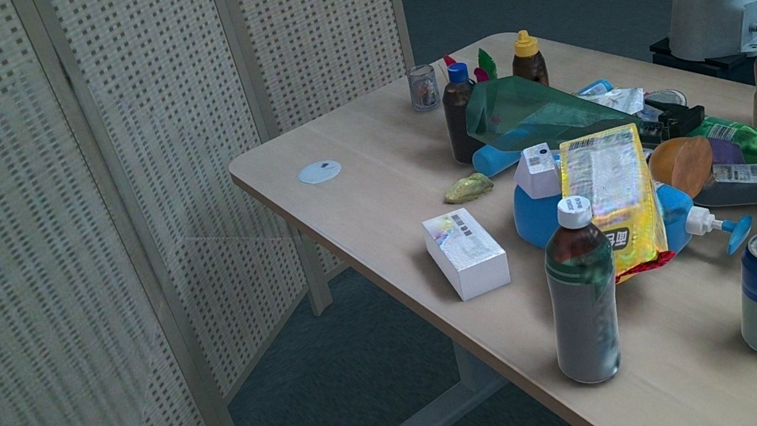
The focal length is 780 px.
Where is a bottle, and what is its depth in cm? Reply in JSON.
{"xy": [596, 354], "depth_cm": 77.6}
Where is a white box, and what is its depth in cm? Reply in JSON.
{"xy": [472, 262], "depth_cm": 94.5}
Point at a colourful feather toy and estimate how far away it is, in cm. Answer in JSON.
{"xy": [485, 73], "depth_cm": 118.1}
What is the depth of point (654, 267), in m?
0.830
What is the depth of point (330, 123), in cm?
149.7
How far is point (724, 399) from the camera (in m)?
0.752
